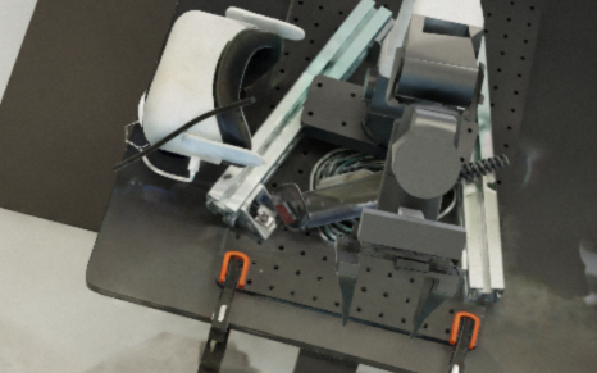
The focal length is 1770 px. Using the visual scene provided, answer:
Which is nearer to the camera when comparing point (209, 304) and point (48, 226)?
point (209, 304)

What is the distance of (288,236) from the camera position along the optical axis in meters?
2.008

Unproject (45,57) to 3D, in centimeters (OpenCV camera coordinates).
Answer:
(-41.9, -21.4, 293.2)

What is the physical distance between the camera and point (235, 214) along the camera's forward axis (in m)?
1.976

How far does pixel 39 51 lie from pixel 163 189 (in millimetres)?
973

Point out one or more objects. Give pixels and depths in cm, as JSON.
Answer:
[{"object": "headset", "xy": [177, 91], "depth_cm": 191.6}]

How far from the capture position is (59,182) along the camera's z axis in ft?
9.266

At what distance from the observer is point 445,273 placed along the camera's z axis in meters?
1.578

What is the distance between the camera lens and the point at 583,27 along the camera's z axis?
86.48 inches

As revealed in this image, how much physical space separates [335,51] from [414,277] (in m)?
0.286

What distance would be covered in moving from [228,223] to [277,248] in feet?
0.202

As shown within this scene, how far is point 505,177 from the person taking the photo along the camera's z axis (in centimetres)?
207.4

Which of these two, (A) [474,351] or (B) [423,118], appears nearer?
(B) [423,118]

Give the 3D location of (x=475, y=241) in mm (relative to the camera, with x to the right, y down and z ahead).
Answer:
(199, 62, 1987)

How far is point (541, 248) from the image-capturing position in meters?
2.050

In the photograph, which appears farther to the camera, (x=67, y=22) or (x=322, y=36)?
(x=67, y=22)

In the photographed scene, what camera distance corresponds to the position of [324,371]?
7.262ft

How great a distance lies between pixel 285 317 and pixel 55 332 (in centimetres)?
82.3
